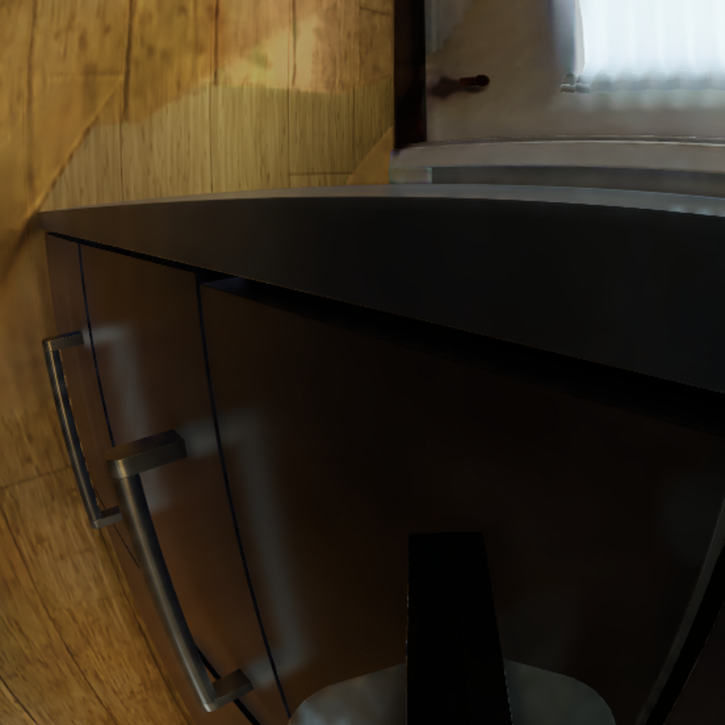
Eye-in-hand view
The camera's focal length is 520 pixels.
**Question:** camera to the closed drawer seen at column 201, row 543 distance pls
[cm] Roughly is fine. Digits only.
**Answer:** 24

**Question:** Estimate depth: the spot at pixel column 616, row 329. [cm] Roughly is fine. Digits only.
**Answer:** 6

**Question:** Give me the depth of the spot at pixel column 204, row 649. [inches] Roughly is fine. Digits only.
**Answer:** 14

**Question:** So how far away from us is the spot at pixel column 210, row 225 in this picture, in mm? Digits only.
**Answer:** 140

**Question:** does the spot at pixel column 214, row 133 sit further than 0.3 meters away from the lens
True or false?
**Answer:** true

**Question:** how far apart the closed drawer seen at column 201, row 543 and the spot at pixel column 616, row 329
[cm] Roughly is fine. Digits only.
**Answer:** 23

